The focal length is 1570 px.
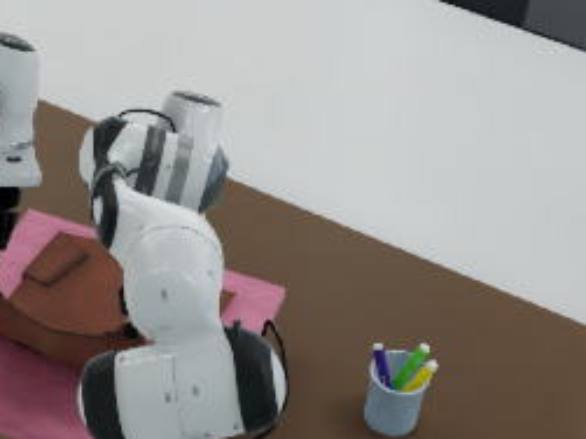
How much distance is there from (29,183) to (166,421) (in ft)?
1.816

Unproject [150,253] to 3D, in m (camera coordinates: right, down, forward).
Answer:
(-0.153, 0.036, 1.674)

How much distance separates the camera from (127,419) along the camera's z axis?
63.62 inches

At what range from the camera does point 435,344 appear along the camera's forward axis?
2.574m

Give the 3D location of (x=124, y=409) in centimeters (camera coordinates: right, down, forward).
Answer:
(-17.4, 19.7, 161.4)

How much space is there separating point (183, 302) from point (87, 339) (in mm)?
565

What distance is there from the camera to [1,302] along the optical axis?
219.6 centimetres

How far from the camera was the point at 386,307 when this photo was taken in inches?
103.50

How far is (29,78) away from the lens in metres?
2.045

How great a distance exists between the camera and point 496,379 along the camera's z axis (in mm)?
2529

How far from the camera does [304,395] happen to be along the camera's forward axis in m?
2.454

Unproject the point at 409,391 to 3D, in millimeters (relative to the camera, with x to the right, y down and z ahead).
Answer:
(177, 260, 2381)

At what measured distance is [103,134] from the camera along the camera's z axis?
191.4cm

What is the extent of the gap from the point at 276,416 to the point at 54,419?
66.9cm

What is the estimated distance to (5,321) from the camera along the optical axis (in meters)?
2.240
